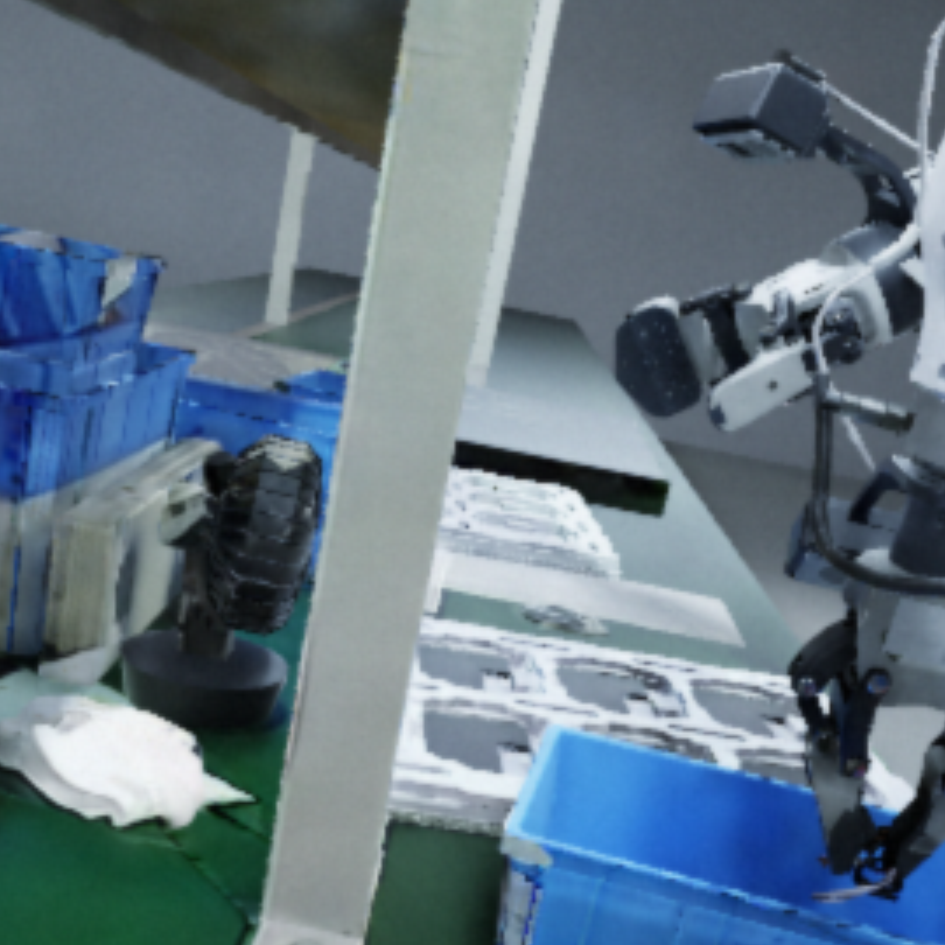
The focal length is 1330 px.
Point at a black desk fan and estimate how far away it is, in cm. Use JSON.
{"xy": [250, 502], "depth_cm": 65.9}
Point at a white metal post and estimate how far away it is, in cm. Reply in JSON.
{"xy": [344, 782], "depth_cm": 49.8}
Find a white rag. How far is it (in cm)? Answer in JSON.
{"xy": [145, 782], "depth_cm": 58.8}
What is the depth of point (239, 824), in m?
0.597
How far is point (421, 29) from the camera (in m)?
0.427
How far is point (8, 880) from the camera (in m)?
0.515
